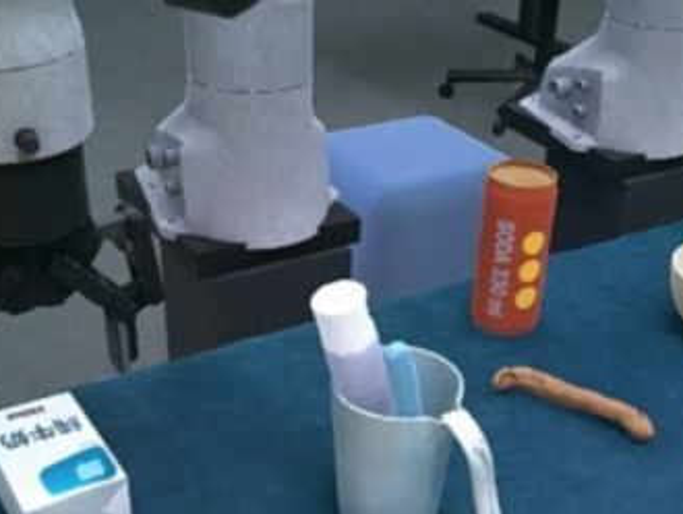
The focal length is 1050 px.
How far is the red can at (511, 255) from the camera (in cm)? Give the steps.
True size ≈ 14.5 cm
Edge pixels: (500, 335), (525, 159)
Size in pixels = √((525 - 500)² + (335 - 159)²) = 178 px
Depth = focal length × true size / size in pixels = 1050 × 14.5 / 178 = 85.5 cm
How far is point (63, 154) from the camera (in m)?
0.53
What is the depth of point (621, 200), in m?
1.19
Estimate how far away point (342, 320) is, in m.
0.58
